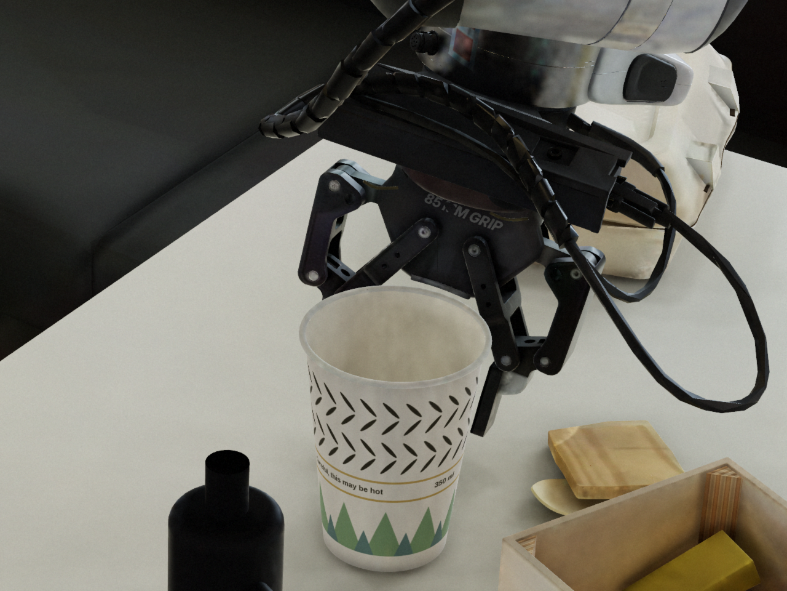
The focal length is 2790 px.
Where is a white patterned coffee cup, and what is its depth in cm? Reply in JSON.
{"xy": [417, 398], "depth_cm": 125.6}
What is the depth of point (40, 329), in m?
2.19
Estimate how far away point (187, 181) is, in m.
2.20
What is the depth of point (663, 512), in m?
1.29
